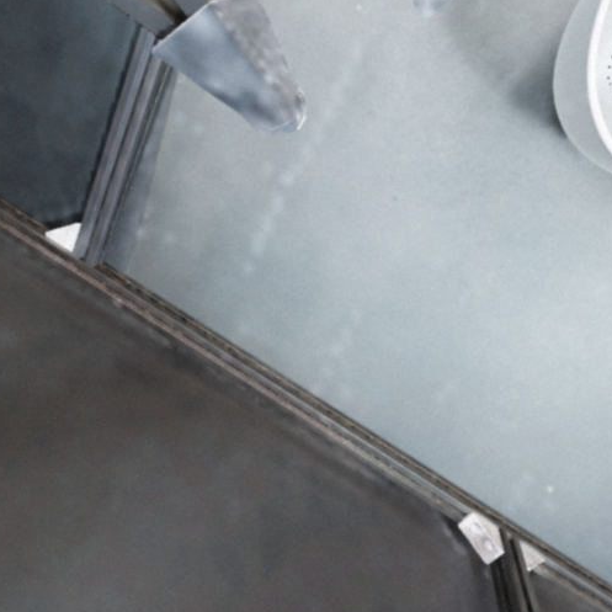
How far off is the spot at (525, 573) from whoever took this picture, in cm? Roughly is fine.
34 centimetres
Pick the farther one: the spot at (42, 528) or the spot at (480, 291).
the spot at (480, 291)
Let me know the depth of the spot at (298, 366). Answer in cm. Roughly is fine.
38 centimetres
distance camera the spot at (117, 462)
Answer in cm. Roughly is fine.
26 centimetres
